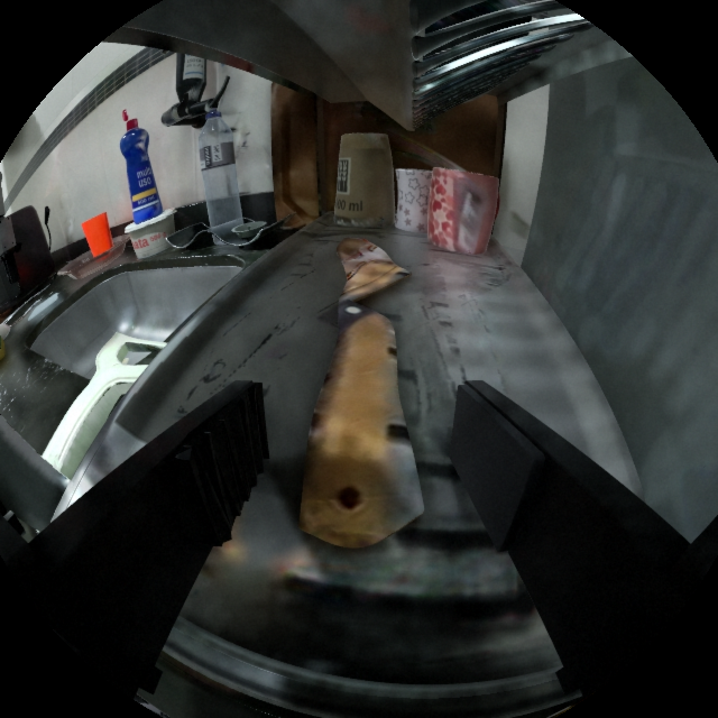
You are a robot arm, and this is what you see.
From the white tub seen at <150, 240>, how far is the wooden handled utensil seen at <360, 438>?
I get 58 centimeters.
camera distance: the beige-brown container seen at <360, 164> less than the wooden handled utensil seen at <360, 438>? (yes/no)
no
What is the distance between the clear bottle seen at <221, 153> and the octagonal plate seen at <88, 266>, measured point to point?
About 42 centimeters apart.
